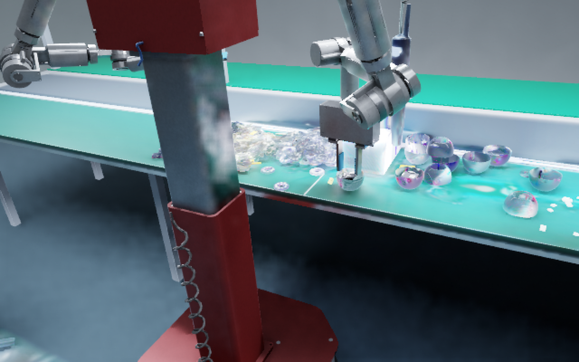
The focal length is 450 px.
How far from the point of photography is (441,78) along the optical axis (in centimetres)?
203.8

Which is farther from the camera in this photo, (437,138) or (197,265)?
(437,138)

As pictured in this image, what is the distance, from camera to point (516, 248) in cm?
96.5

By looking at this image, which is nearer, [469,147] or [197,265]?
[197,265]

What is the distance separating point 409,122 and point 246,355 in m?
0.94

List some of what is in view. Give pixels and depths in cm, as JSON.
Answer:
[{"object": "rounded open shell", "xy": [551, 179], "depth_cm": 113.9}]

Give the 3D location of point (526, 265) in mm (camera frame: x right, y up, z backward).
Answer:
(1084, -386, -2071)

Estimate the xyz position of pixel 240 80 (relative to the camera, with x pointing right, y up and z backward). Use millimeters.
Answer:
(-241, 488, -2217)

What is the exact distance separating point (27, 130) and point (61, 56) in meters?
0.74

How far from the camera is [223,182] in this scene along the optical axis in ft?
3.29

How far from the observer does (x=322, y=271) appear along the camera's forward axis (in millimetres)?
2123

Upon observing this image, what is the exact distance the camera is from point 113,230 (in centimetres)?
256.2

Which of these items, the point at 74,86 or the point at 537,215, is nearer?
the point at 537,215

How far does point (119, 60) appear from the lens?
4.072ft

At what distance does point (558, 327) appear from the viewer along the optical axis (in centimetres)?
174.3

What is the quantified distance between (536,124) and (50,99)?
2.06 m

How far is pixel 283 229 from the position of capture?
8.072 ft

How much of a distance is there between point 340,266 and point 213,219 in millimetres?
1274
